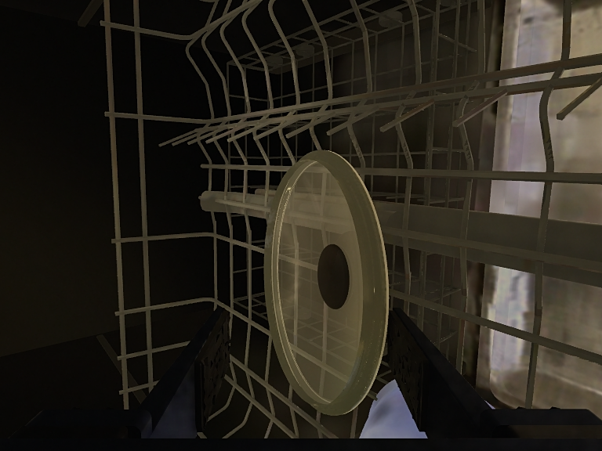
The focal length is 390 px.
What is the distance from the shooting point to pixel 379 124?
0.68 metres

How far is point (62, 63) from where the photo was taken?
0.64 meters

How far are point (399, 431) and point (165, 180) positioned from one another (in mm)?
676

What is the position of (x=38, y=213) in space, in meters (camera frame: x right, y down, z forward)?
(-0.431, -0.020, 0.644)

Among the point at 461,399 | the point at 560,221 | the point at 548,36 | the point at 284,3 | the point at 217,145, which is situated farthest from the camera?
the point at 284,3

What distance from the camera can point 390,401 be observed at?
0.23m

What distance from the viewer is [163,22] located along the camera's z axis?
2.110 ft

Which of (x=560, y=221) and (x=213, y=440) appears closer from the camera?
(x=213, y=440)

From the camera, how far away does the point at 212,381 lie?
0.14m

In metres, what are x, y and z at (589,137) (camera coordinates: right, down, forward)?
(0.327, -0.100, 0.444)

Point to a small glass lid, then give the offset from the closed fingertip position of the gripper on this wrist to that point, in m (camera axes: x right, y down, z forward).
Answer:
(314, 245), offset (0.006, -0.037, 0.091)

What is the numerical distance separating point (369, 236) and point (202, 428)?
10.2 centimetres

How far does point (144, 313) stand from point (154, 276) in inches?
2.95

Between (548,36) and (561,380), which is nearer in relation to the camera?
(548,36)

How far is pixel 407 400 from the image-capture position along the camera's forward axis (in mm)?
144

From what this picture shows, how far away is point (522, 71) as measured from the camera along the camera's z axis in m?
0.17

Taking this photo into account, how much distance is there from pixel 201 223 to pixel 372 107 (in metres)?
0.65

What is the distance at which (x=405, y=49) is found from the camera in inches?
24.79
